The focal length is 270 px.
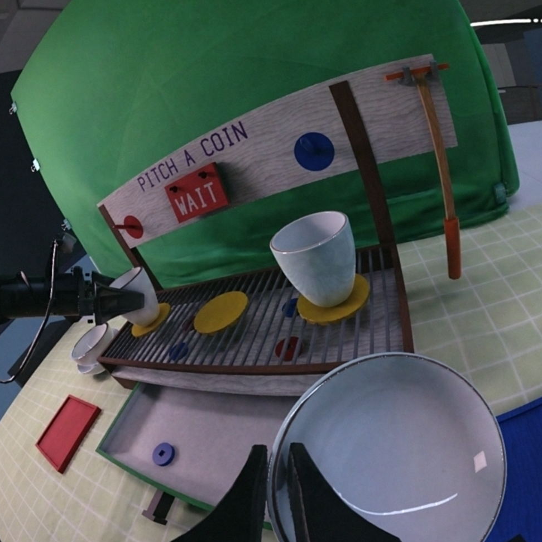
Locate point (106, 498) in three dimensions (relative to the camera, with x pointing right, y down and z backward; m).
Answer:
(-0.200, 0.277, -0.207)

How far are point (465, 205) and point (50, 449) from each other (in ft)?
2.731

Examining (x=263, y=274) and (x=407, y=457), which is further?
(x=263, y=274)

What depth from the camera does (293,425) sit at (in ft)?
0.346

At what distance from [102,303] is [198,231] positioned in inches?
9.74

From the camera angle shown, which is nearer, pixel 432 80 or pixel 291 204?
pixel 432 80

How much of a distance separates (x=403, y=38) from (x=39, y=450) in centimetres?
89.9

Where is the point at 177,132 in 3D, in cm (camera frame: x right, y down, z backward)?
(-16.6, -24.6, -42.3)

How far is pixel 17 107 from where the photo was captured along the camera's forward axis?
44.3 cm

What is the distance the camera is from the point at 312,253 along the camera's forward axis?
0.207m

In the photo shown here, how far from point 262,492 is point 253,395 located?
207 millimetres

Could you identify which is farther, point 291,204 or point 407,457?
point 291,204

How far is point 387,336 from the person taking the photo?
0.199m

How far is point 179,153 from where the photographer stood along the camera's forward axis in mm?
312

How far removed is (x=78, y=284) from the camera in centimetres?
29.6

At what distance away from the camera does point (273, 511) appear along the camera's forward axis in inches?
2.98

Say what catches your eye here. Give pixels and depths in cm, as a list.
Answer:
- blue coin (163, 461): 23.2 cm
- rake (452, 267): 26.0 cm
- sign (195, 194): 32.4 cm
- white cup (312, 247): 20.5 cm
- red tray (68, 438): 30.9 cm

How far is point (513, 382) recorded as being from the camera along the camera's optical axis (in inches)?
6.38
